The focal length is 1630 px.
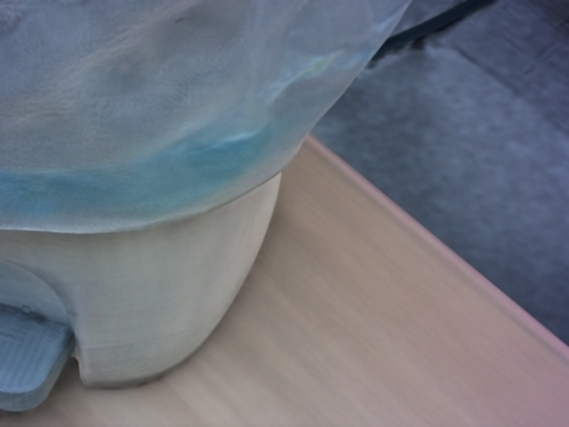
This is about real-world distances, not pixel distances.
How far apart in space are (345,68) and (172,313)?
119mm

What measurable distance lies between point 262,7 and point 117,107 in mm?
55

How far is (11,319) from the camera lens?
620mm

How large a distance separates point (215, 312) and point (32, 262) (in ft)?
0.307

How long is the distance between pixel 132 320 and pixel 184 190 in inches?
3.06

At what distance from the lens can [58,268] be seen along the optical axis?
58.0 centimetres

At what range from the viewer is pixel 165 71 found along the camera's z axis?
0.504 metres

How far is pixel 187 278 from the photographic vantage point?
23.79 inches

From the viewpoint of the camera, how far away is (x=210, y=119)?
52.0cm

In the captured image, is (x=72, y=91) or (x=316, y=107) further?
(x=316, y=107)

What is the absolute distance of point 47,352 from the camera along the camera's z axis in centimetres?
60.8

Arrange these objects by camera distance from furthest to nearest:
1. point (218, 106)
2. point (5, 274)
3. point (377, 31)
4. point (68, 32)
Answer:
1. point (5, 274)
2. point (377, 31)
3. point (218, 106)
4. point (68, 32)

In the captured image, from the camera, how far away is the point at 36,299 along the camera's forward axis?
612 millimetres

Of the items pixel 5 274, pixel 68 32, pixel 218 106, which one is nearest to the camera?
pixel 68 32

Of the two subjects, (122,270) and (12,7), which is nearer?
(12,7)

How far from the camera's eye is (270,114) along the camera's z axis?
55.1 cm

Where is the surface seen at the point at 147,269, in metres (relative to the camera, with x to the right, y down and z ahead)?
(-0.049, 0.020, 0.583)

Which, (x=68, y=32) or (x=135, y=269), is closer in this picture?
(x=68, y=32)

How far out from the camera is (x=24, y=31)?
487 mm

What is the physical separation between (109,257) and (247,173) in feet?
0.193

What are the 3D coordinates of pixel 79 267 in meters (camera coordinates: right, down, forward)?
(-0.073, 0.019, 0.578)

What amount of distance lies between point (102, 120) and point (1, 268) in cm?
11.6

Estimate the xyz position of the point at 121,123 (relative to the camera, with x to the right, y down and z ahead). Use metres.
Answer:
(-0.051, -0.028, 0.508)
